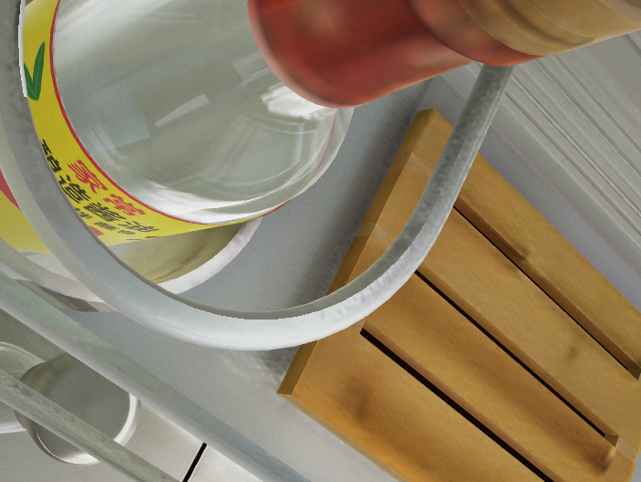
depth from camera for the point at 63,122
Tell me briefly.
Somewhere near 174 mm.
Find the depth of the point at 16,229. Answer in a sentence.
The point at 16,229 sits about 234 mm away.
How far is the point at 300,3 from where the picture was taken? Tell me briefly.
About 136 mm from the camera.
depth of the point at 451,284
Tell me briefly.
Close to 268 mm.
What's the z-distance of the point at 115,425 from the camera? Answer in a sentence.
It's about 551 mm away.
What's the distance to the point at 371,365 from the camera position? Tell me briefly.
Around 251 mm.
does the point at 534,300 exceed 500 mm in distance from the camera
no
